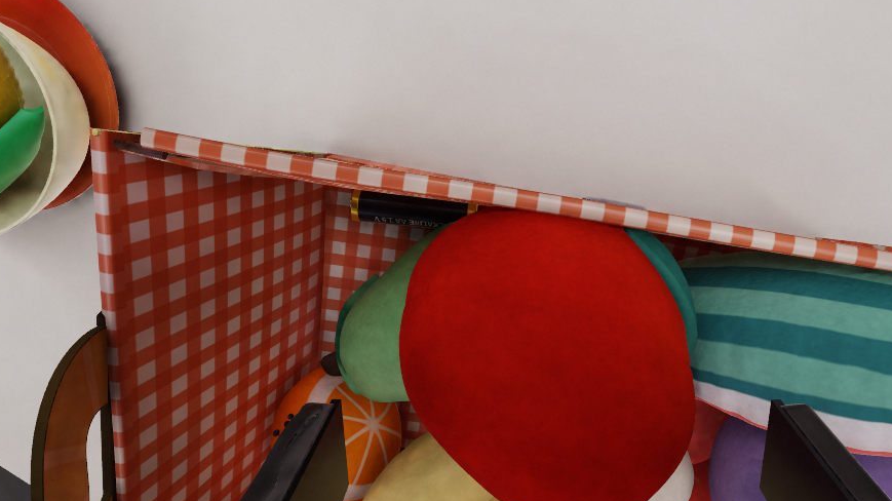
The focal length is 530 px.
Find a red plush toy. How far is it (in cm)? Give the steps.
Position in the image: (526, 297)
Endpoints: (399, 344), (694, 394)
Size in the image = sqrt((694 - 399)^2 + (394 - 344)^2) = 299 px
True size ≈ 6.5 cm
Distance from the camera = focal length * true size / size in the image = 530 * 6.5 / 299 = 11.5 cm
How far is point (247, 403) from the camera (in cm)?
19.8
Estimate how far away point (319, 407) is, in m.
0.101
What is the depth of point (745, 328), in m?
0.141
